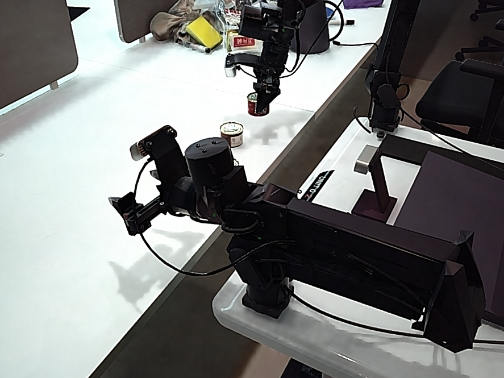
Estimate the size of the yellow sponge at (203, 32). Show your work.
Actual size ≈ 10.9 cm
Edge pixels: (192, 22), (217, 46)
Apparent size = √((217 − 192)² + (46 − 22)²) = 35 px
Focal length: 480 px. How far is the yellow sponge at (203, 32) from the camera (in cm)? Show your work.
Depth = focal length × actual size / apparent size = 480 × 10.9 / 35 = 149.5 cm
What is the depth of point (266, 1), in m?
1.548
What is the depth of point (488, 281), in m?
0.735
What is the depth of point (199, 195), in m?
0.658
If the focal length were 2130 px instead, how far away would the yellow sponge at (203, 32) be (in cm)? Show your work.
Depth = focal length × actual size / apparent size = 2130 × 10.9 / 35 = 663.3 cm
